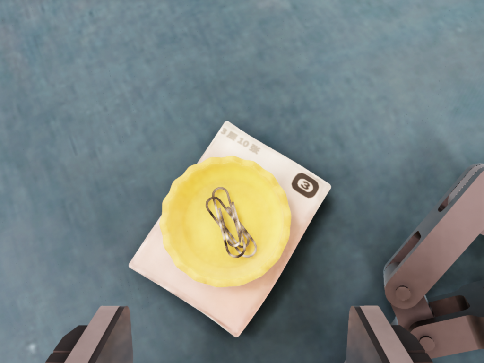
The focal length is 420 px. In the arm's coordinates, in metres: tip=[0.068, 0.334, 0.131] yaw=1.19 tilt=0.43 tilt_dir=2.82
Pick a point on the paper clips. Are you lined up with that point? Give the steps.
Paper clips: pixel (234, 220)
Going straight down, the gripper lands at: (244, 314)
Offset right in the image: about -0.004 m
Offset up in the image: about 0.036 m
Image right, in the arm's axes = (cos(yaw), sin(yaw)) = (cos(1.19), sin(1.19)) = (0.372, 0.928)
Image up, in the arm's axes = (-sin(yaw), cos(yaw)) = (-0.928, 0.372)
Move = offset right * image right + offset up * image up = -0.004 * (0.372, 0.928) + 0.036 * (-0.928, 0.372) = (-0.035, 0.010) m
Target = tip + move = (0.068, 0.334) + (-0.035, 0.010) = (0.033, 0.344) m
Distance to move = sqrt((-0.035)^2 + 0.010^2) = 0.036 m
Lined up (within 0.02 m)? 0.036 >= 0.02, so no
